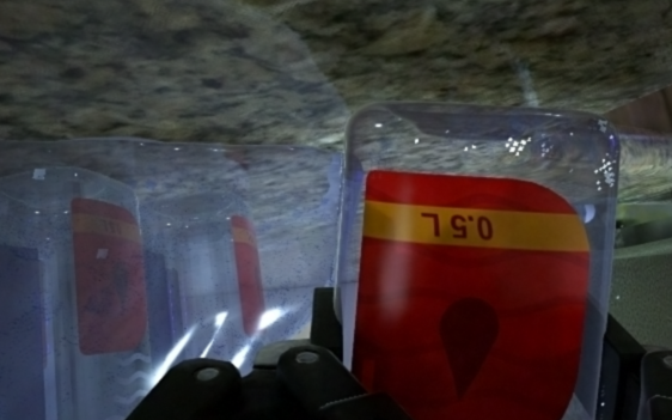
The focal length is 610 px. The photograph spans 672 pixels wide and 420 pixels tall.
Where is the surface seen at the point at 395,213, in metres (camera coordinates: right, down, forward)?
(0.012, 0.001, 0.127)

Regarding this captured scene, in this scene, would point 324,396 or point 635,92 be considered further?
point 635,92

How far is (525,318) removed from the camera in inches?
5.01

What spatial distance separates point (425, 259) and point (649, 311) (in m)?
1.59

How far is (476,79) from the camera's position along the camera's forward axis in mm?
227

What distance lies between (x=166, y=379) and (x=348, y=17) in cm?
10.8

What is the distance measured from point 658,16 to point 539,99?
67mm

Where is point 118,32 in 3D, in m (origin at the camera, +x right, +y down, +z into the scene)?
(-0.057, -0.046, 0.159)

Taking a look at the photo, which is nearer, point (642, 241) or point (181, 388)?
point (181, 388)

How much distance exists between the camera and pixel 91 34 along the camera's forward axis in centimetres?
15.8

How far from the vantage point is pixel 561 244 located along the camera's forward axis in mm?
126

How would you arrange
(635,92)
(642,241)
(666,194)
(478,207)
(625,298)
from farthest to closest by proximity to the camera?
1. (625,298)
2. (642,241)
3. (666,194)
4. (635,92)
5. (478,207)

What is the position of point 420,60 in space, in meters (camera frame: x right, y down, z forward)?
(0.028, -0.050, 0.203)

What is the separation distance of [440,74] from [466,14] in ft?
0.14

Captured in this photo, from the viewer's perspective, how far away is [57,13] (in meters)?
0.15

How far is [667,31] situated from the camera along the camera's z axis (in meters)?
0.21

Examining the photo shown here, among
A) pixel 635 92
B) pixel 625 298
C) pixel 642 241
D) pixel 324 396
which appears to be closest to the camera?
pixel 324 396

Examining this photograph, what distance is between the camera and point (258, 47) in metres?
0.18

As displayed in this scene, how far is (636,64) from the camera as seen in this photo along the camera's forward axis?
236 millimetres

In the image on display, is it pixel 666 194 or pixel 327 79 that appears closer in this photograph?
pixel 327 79

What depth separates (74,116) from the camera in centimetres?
20.6

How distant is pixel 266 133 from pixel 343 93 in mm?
44

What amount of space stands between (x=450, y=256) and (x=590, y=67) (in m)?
0.14
